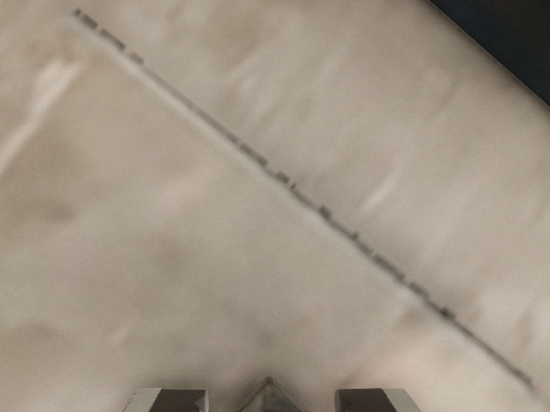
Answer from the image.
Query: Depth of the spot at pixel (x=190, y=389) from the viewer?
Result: about 74 mm
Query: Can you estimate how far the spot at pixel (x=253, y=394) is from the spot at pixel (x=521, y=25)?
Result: about 93 mm
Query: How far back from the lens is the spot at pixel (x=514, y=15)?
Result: about 74 mm
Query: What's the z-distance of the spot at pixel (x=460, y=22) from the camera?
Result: about 84 mm
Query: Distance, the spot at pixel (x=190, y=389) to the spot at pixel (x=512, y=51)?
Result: about 100 mm
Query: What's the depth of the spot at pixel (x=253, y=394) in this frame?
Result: about 77 mm
